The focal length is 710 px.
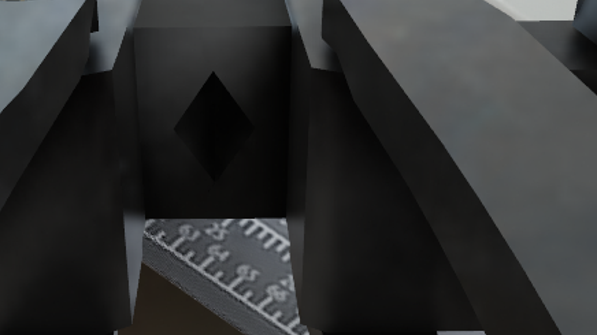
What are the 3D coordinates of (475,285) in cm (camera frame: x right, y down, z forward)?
(0.6, 0.4, 2.6)

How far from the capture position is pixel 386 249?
5.4 cm

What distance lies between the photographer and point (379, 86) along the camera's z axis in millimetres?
37

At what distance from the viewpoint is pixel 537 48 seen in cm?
3.8

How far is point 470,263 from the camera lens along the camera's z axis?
27 mm

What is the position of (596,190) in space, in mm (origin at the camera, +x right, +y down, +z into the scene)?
(10, 1, 26)

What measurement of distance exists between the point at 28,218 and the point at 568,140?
37 millimetres

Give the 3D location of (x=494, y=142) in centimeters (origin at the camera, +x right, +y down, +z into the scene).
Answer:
(0.8, -0.1, 2.9)

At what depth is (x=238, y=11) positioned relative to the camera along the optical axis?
0.201ft

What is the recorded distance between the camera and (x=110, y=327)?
0.183ft

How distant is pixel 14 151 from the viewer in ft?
0.104

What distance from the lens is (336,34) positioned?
0.155 feet

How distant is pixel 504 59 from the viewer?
0.037m
